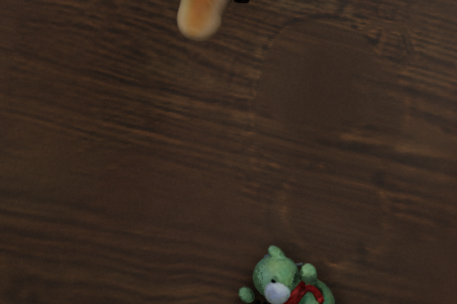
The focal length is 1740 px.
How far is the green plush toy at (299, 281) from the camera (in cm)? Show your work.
True span ≈ 3.9 cm
Edge pixels: (271, 303), (316, 269)
Span in pixels = √((316 - 271)² + (303 - 269)²) = 56 px
Depth = focal length · true span / span in pixels = 1740 · 3.9 / 56 = 121.2 cm
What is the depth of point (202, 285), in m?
1.247
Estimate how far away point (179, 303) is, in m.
1.244
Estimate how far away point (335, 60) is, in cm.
128.3
